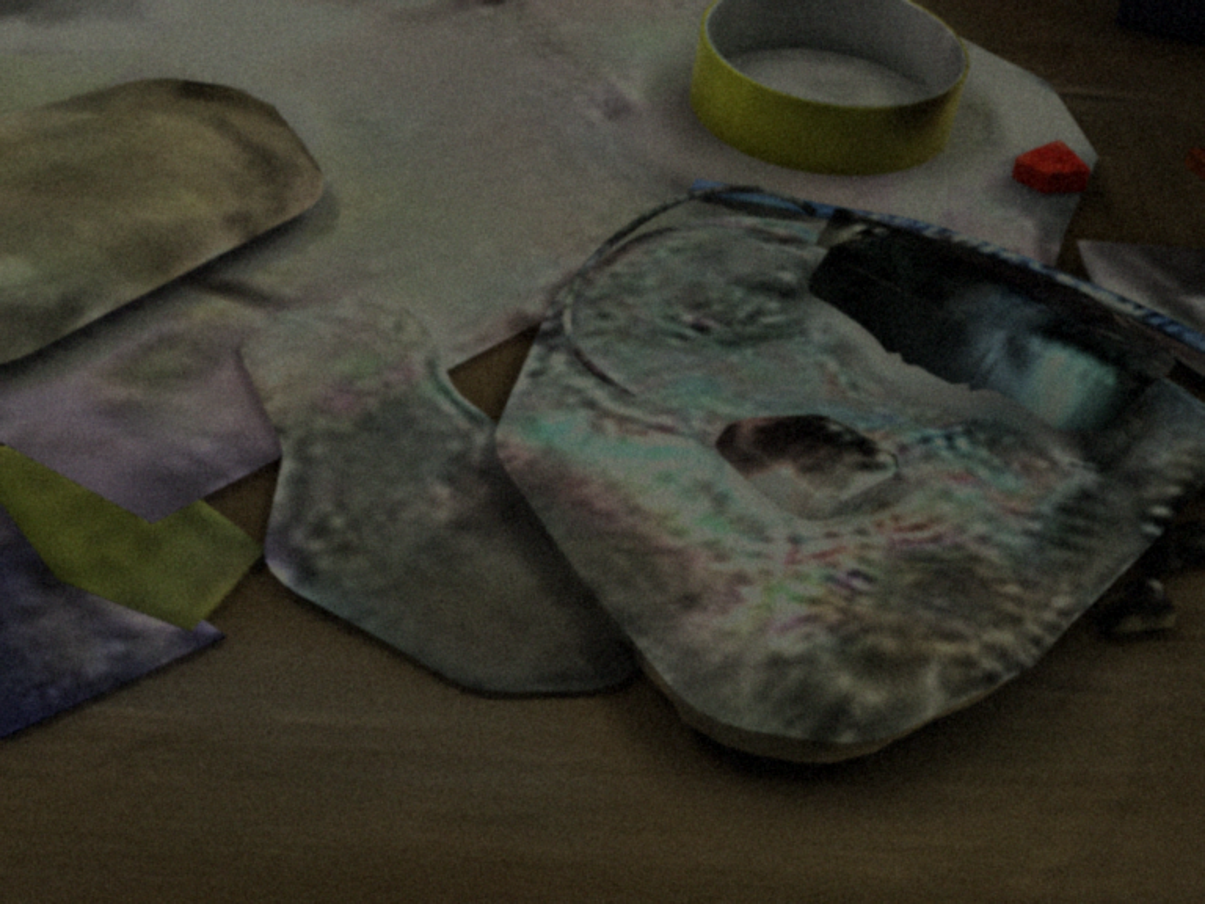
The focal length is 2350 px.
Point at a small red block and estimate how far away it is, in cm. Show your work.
Position in the image: (1053, 159)
Opposite edges: (1017, 158), (1088, 175)
Size in the image = sqrt((1088 - 1017)**2 + (175 - 158)**2) = 73 px
True size ~ 2.3 cm
Depth = focal length * true size / size in the image = 2350 * 2.3 / 73 = 74.0 cm
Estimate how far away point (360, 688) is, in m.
0.527
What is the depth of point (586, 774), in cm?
51.4
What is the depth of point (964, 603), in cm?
54.1
